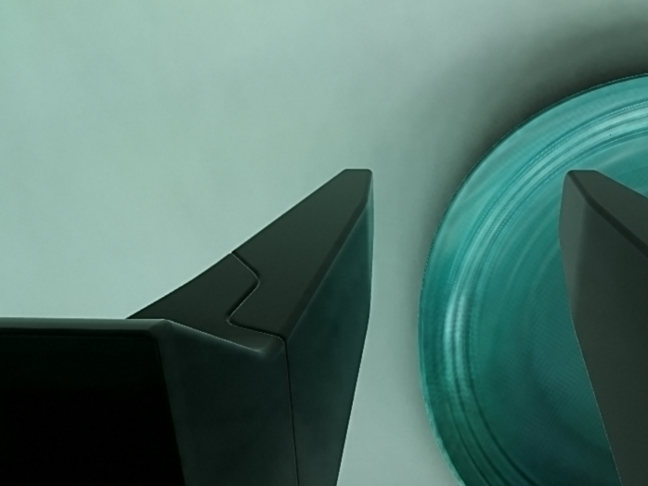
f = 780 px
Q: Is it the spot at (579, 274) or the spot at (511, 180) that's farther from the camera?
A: The spot at (511, 180).
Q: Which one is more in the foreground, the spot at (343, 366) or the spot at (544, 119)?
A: The spot at (343, 366).
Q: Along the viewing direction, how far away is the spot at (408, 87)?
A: About 25.5 cm.
